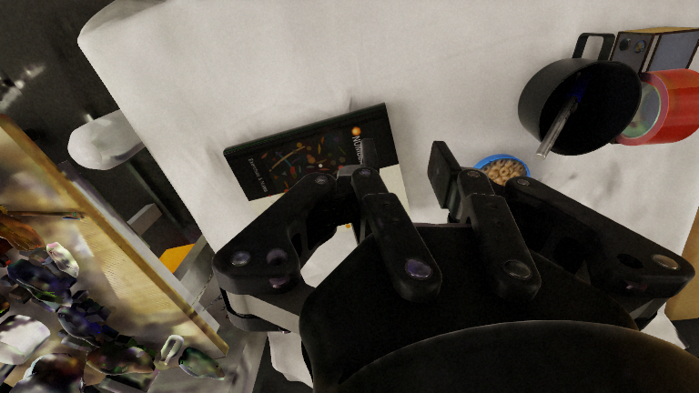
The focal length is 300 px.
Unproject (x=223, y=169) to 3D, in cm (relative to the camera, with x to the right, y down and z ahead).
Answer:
(-23.3, -5.0, 54.8)

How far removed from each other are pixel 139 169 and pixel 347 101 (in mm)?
1317

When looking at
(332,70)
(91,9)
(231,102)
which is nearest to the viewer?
(332,70)

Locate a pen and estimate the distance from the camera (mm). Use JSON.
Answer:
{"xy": [578, 88], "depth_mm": 422}

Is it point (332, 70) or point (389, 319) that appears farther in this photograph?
point (332, 70)

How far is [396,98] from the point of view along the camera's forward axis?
473 mm

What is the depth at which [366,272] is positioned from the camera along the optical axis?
0.081m

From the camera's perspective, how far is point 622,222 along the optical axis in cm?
58.0

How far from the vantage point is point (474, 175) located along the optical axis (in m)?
0.123

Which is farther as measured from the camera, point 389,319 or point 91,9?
point 91,9

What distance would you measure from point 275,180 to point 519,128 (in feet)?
1.386

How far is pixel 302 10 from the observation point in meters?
0.415

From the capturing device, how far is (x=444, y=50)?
435 mm

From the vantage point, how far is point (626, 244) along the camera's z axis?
0.089 meters

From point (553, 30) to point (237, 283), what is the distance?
531 millimetres

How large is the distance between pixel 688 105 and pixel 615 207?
260mm

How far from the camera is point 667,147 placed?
50.0 centimetres

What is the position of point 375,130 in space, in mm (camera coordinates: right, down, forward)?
(41, -105, 472)
